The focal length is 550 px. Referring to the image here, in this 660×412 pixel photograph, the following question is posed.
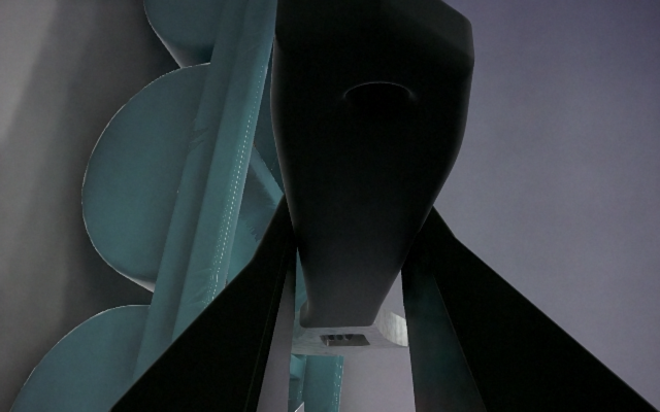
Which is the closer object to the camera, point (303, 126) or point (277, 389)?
point (303, 126)

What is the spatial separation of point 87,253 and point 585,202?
0.439 meters

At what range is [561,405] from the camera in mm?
66

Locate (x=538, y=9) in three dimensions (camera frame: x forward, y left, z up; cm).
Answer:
(62.0, -23.5, 22.1)

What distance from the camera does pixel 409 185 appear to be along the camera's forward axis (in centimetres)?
8.3

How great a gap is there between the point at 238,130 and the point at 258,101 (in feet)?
0.066

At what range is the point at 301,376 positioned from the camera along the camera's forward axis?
45.1cm

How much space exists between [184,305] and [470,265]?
0.134 m

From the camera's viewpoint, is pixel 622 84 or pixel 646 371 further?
pixel 622 84

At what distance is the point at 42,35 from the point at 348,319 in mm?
185

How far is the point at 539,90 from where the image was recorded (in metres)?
0.579

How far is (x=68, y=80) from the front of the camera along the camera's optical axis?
0.839 feet

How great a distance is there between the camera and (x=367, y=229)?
3.88 inches

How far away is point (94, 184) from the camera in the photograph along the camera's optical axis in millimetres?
258

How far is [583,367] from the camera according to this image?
71 millimetres

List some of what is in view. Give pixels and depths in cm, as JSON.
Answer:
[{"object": "adjustable wrench", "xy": [336, 136], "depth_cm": 7.1}]

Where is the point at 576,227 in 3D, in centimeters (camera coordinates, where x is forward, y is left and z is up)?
(51.3, -23.0, -2.0)

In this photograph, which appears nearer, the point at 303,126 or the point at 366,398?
the point at 303,126
